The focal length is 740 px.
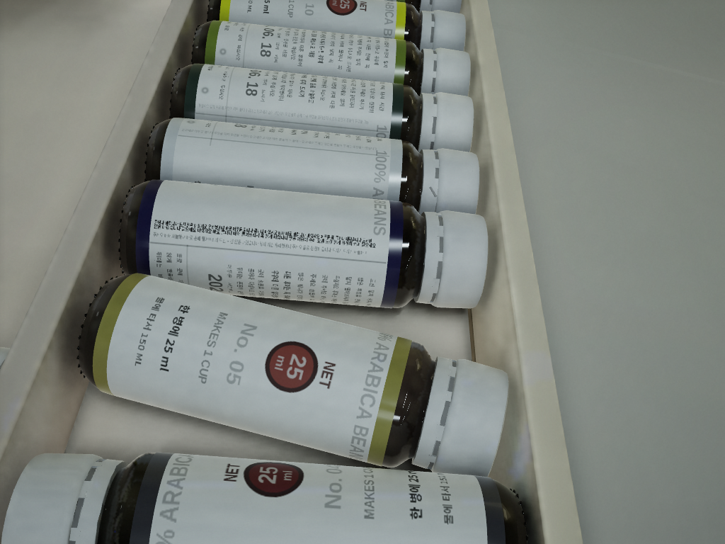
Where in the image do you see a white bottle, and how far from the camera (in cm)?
[351, 234], 15.5 cm

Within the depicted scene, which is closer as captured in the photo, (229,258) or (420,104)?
(229,258)

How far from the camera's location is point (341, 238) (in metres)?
0.154

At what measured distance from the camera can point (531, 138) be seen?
230 mm

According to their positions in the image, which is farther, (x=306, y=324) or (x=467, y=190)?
(x=467, y=190)

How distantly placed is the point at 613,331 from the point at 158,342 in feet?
0.351

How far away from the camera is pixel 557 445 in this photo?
0.122 meters

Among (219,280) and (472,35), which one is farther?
(472,35)

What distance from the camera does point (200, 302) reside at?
136mm

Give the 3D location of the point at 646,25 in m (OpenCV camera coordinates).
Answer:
(0.112, -0.097, 0.291)

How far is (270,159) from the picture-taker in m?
0.170

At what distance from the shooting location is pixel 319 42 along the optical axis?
0.205 m

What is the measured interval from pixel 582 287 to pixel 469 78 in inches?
2.63

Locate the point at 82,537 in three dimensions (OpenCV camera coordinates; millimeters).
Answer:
(-41, 39, 108)

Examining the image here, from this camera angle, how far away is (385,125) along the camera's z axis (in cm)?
18.8

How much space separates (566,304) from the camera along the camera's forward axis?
18.2cm

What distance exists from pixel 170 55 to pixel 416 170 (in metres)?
0.076

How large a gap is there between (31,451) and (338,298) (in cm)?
6.7
